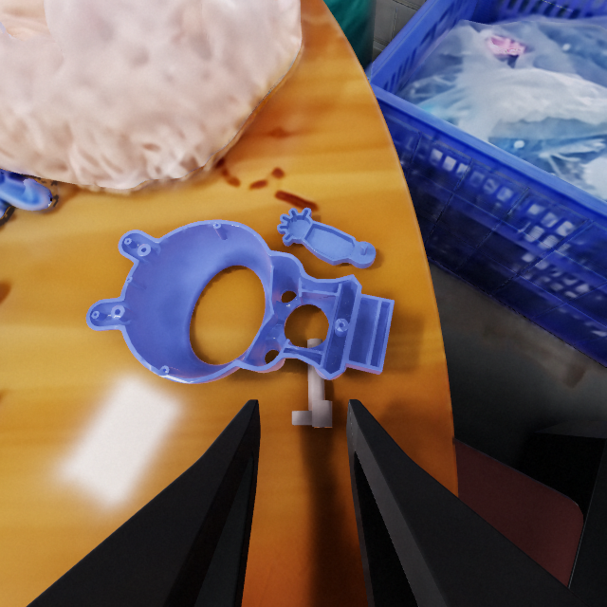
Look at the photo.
Of the pale peg at [315, 394] and the blue toy body shell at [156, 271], the one the claw is nearest to is the pale peg.
Along where the gripper points, the separation between its tips and the spot at pixel [112, 47] is 81 mm.
To bring the jaws onto the spot at pixel [79, 126] vertically in the wrist view, the gripper should travel 82 mm up.
Relative to where the gripper currently aims, the spot at pixel [138, 327] lies 62 mm to the left and 14 mm up.
The range from the camera to the spot at pixel [79, 126] is 136 mm.
